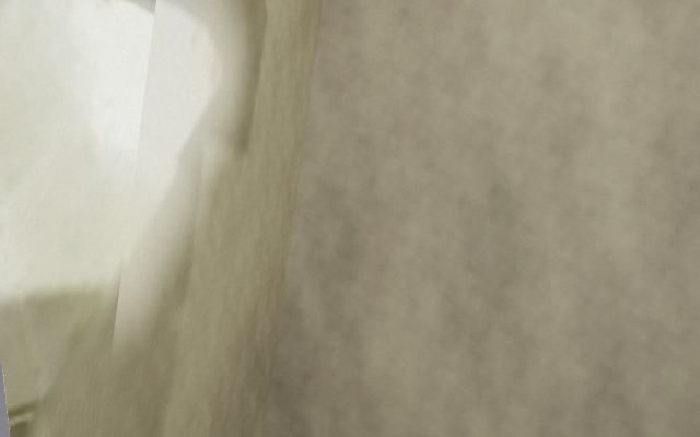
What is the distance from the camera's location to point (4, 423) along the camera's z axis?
0.095 metres

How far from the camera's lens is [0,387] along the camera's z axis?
0.094 m

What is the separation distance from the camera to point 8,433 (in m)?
0.096
